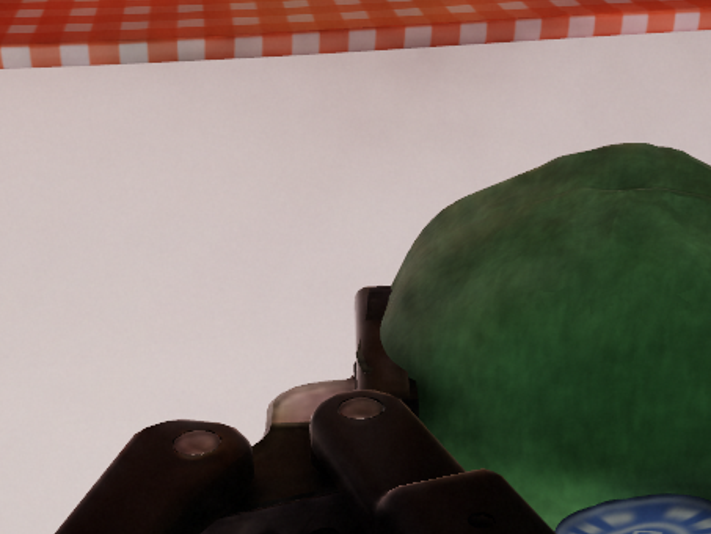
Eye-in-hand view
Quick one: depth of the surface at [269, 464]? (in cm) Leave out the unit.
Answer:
12.4
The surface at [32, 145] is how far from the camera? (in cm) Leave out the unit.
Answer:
29.7
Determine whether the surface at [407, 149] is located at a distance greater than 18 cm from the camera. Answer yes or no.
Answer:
yes
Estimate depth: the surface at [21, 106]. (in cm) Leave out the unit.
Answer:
29.4
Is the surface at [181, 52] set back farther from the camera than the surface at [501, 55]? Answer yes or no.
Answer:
no
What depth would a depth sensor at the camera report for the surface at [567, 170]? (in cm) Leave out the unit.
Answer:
14.8
